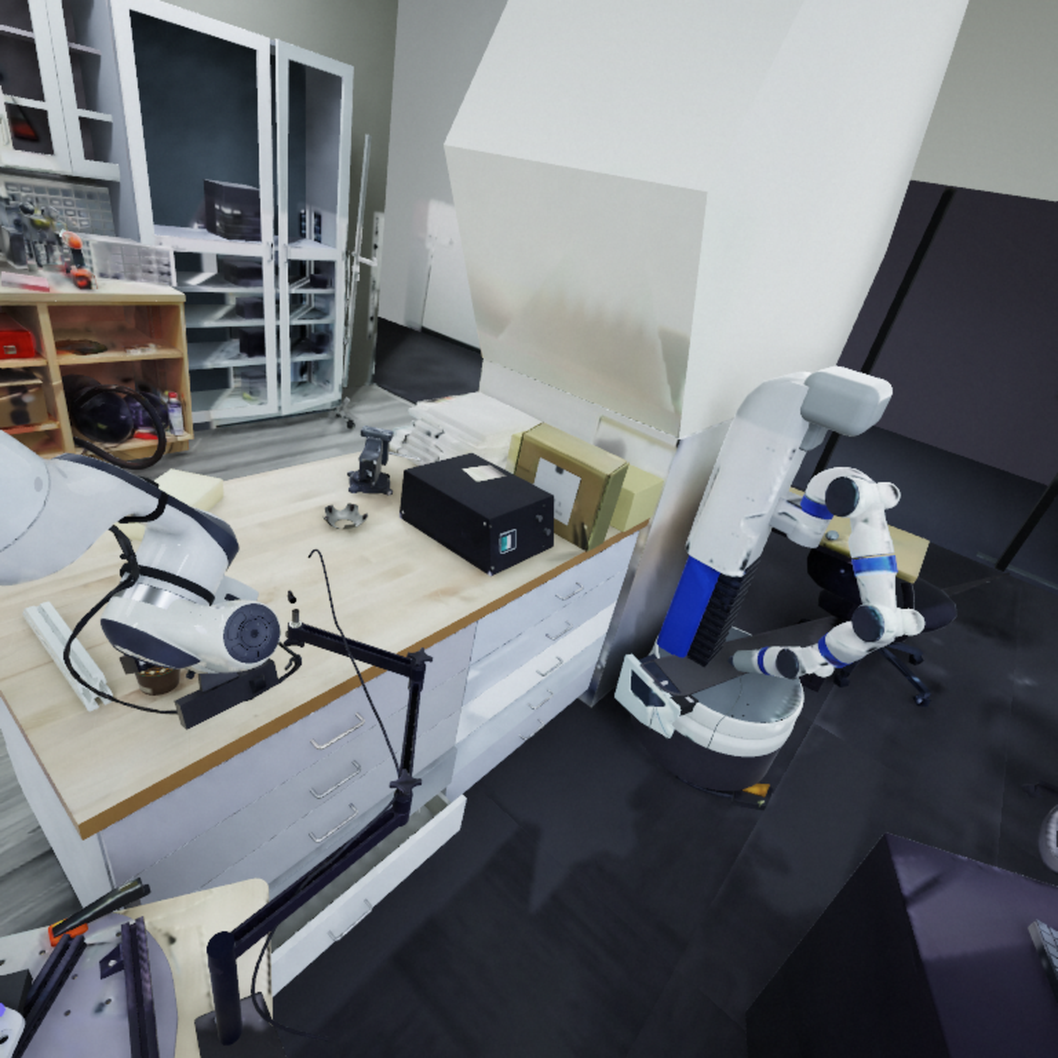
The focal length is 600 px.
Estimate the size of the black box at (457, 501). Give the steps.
Real size ≈ 43.3 cm
Opposite edges: (403, 472), (547, 549)
Apparent size = √((547 − 403)² + (549 − 472)²) = 163 px
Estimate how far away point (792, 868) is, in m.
1.938
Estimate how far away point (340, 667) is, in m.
1.135
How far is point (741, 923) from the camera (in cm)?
175.2
